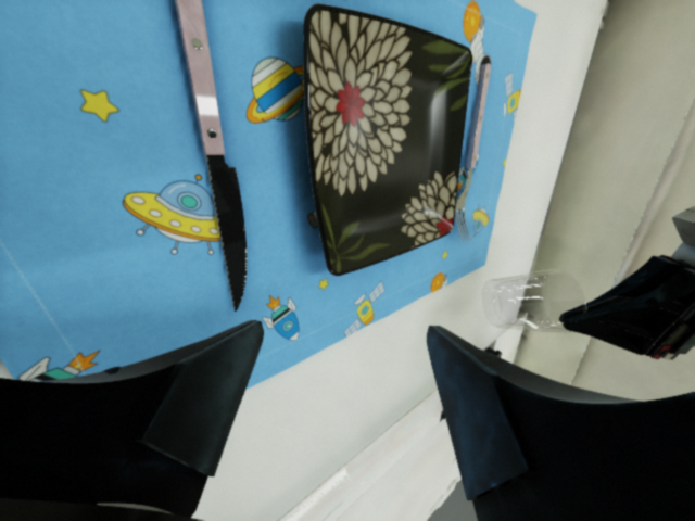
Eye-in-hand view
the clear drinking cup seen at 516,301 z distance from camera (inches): 13
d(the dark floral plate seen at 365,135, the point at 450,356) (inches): 8
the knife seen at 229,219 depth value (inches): 8
